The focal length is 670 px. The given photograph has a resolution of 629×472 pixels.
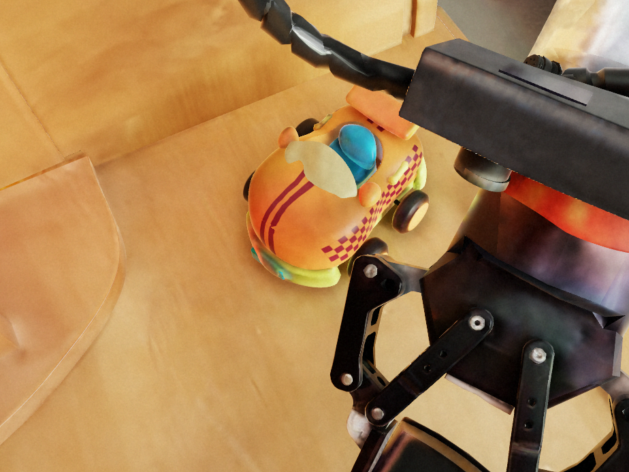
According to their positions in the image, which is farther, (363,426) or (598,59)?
(363,426)

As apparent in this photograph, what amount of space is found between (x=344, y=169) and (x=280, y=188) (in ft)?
0.124

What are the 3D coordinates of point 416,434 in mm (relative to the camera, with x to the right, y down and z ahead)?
(45, 89, 298)

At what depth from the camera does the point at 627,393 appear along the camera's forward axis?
0.255 m

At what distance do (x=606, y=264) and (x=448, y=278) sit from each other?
6.1cm

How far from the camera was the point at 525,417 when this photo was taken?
0.255 m

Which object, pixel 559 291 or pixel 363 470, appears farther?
pixel 363 470

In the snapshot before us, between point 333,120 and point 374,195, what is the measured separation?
6.6 centimetres

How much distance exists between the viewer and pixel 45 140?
418 millimetres

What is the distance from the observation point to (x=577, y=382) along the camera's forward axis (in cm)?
25.5

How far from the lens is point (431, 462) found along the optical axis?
0.286m

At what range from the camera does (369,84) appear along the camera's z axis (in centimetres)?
21.3

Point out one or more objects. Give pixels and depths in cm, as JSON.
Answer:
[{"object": "orange toy car", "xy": [319, 199], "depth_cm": 36.9}]

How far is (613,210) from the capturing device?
0.174m

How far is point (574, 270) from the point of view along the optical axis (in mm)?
233

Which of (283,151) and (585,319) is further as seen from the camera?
(283,151)

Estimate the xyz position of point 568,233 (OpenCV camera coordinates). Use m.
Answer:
(0.088, -0.001, 0.232)

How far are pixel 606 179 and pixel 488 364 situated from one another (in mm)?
114
